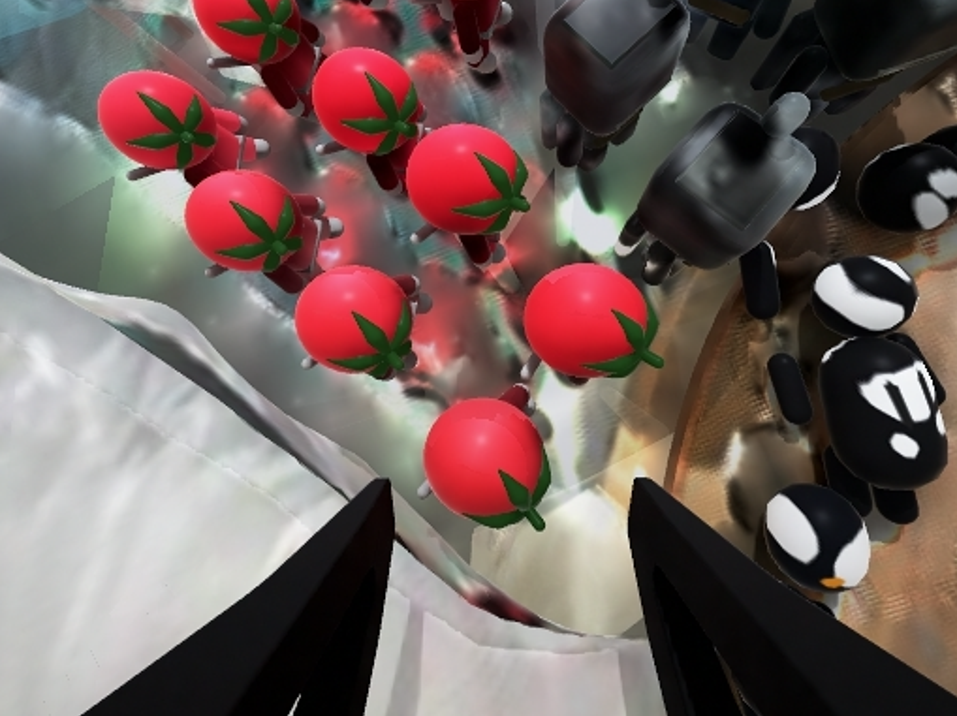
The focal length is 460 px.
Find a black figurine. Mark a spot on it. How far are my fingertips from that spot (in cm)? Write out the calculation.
Where the fingertips would meet: pixel (511, 502), depth ≈ 9.1 cm
Black figurine: pixel (877, 393), depth ≈ 9.8 cm
Forward = object depth - fingertip depth = 9.8 - 9.1 = 0.7 cm
Right of the fingertips ≈ 7.8 cm
Down from the fingertips ≈ -2.0 cm
Distance = sqrt(forward^2 + right^2 + down^2) = sqrt(0.7^2 + 7.8^2 + (-2.0)^2) = 8.1 cm
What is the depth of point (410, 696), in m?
0.109
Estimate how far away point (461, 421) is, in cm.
9.6
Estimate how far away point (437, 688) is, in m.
0.108
